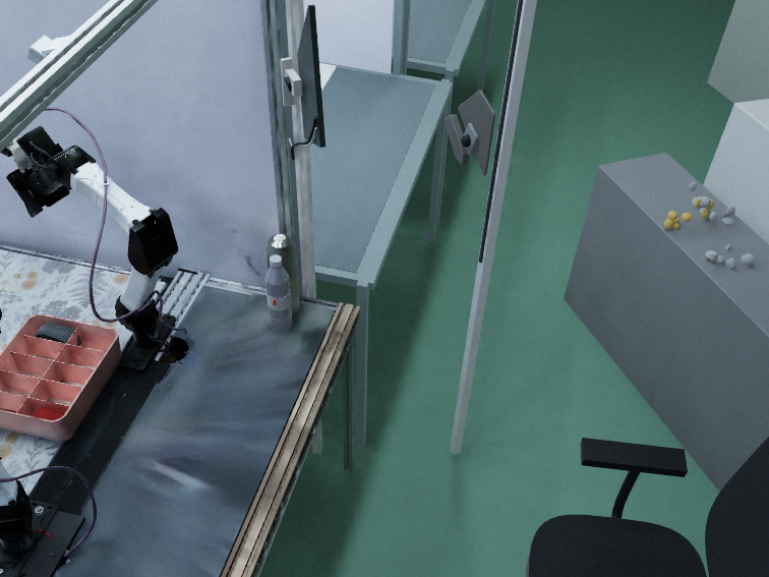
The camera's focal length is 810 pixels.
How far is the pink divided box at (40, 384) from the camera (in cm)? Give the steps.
Real size: about 32.0 cm
Opposite edges: (12, 430), (81, 321)
Size in pixels = sqrt((81 - 12)^2 + (430 - 321)^2) = 129 px
Depth = focal length * real size / size in pixels = 810 * 32.0 / 129 = 200.9 cm
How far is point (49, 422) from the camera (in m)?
1.80
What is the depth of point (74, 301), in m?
2.17
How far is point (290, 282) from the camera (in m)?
2.11
